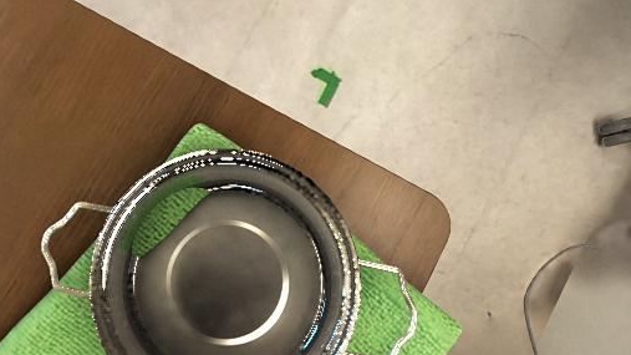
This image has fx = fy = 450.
[INFO] depth of the silver metal pot located at (235, 259): 19 cm.
[INFO] range to point (446, 232): 23 cm.
[INFO] point (163, 255) distance to camera: 19 cm.
[INFO] depth to point (41, 105): 19 cm.
